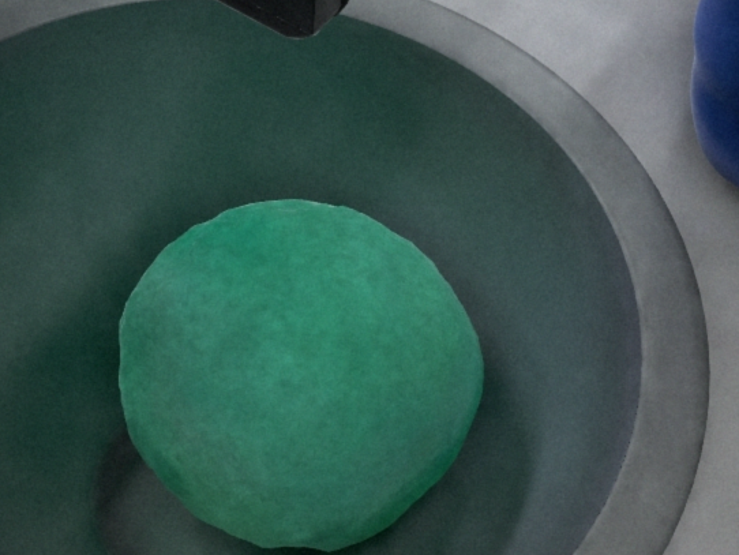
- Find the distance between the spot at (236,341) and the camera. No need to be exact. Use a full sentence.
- From the viewpoint of this photo, the spot at (236,341) is 11 inches away.
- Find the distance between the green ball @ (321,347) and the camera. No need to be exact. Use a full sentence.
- From the viewpoint of this photo, the green ball @ (321,347) is 11 inches away.
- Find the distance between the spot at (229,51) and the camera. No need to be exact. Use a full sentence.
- From the viewpoint of this photo, the spot at (229,51) is 13 inches away.
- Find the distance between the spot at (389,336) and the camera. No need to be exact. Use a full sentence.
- From the viewpoint of this photo, the spot at (389,336) is 11 inches away.
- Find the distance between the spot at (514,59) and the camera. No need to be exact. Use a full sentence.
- From the viewpoint of this photo, the spot at (514,59) is 12 inches away.
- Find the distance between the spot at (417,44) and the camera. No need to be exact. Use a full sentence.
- From the viewpoint of this photo, the spot at (417,44) is 12 inches away.
